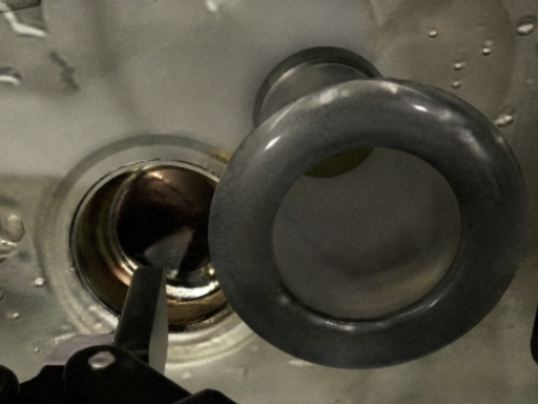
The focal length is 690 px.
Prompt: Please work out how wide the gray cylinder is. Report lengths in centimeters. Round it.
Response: 8cm

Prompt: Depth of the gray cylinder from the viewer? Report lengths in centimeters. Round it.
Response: 21cm

